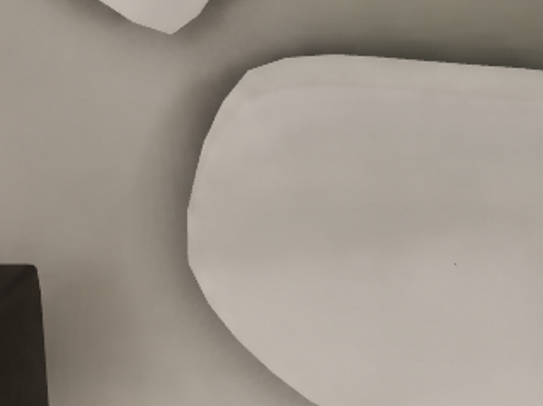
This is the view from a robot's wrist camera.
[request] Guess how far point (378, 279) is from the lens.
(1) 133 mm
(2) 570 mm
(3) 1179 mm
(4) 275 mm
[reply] 1
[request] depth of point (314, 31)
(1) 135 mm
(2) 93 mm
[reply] 1
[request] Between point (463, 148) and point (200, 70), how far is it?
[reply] 19 mm
